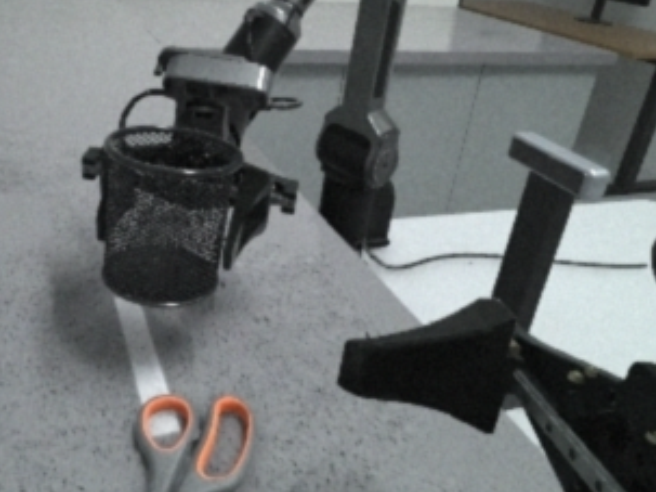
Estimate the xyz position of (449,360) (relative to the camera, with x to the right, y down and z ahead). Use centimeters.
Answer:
(4.9, 4.7, 27.2)

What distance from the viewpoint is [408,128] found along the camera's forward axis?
1.757 metres

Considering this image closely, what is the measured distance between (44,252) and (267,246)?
0.214 m

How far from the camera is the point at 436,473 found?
41.1 cm

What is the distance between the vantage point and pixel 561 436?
0.249 meters

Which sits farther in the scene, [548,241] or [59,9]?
[59,9]

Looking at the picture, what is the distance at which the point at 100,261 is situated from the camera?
54.7cm

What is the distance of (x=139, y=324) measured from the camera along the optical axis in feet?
1.578

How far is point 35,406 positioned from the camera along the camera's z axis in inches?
15.43

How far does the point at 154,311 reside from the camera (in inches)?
19.62

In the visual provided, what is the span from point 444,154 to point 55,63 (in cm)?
116.2

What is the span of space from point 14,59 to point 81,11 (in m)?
0.561

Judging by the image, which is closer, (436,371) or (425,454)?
(436,371)

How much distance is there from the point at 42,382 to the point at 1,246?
19.3 centimetres

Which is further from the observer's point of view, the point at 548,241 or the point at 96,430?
the point at 548,241

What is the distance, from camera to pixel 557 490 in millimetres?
418

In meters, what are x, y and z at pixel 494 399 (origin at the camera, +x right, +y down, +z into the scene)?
(0.070, 0.065, 0.284)

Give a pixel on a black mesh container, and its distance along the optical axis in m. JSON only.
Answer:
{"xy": [191, 291], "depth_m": 0.413}
